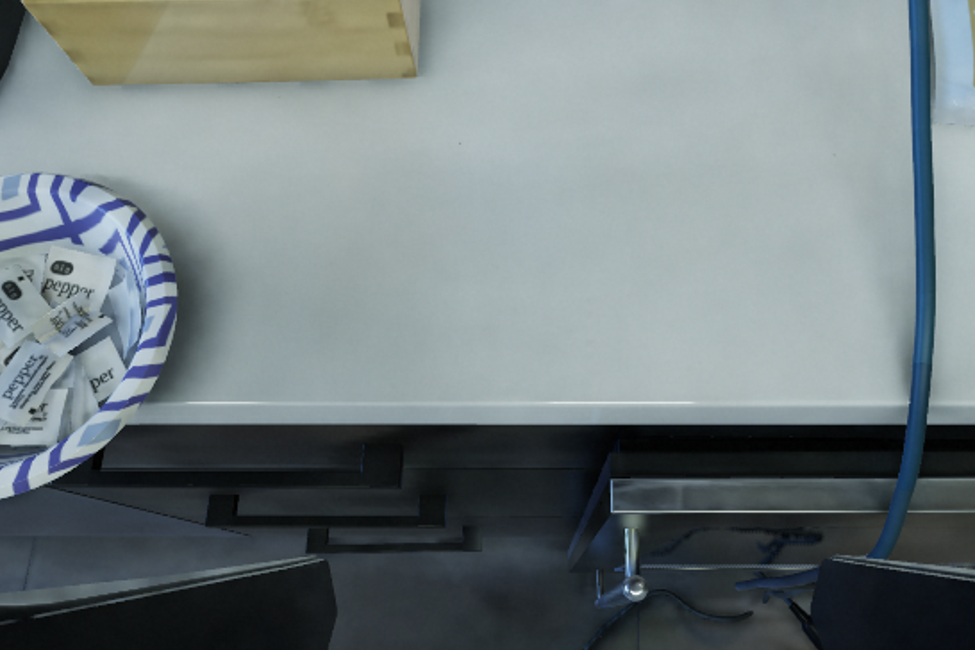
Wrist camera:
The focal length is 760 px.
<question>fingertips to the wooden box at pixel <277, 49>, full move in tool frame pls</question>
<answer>13.8 centimeters left, then 2.7 centimeters up, then 32.9 centimeters forward</answer>
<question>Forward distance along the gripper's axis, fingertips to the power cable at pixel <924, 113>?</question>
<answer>26.5 centimeters</answer>
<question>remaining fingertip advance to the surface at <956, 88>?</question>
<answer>33.4 centimeters</answer>
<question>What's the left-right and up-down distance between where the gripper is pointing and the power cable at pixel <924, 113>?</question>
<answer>16.8 centimeters right, then 0.9 centimeters up</answer>
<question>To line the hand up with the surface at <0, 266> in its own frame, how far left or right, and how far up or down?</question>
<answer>26.4 centimeters left, then 6.1 centimeters down</answer>
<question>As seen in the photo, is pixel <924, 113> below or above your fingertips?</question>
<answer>above</answer>
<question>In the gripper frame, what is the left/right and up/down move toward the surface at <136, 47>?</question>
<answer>20.8 centimeters left, then 2.9 centimeters up</answer>
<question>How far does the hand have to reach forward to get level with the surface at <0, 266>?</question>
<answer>25.4 centimeters</answer>
